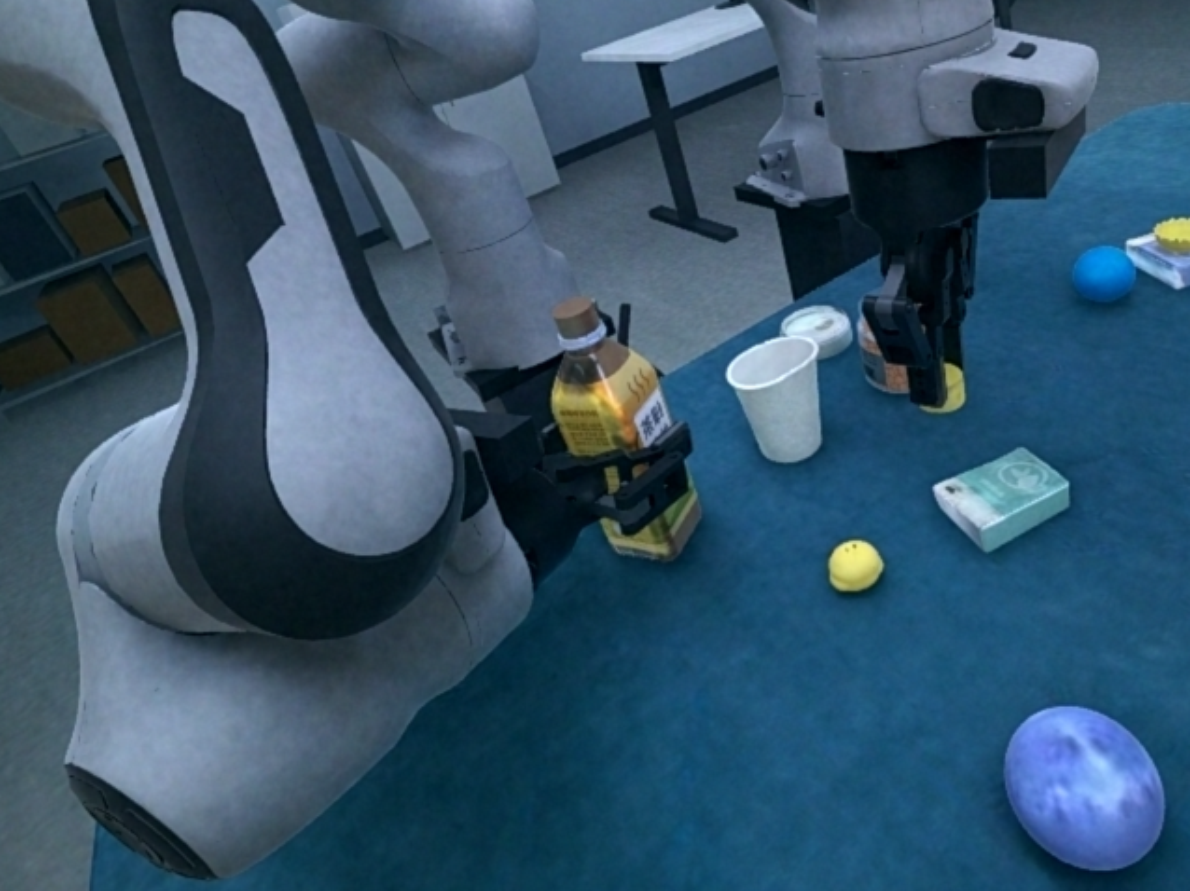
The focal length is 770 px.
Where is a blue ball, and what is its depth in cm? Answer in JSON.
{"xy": [1106, 276], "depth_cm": 67.5}
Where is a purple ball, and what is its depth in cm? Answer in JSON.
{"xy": [1073, 752], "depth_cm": 32.2}
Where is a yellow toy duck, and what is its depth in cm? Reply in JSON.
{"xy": [853, 562], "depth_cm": 48.4}
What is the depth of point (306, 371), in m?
0.25
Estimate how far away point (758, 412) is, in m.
0.60
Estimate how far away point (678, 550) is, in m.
0.56
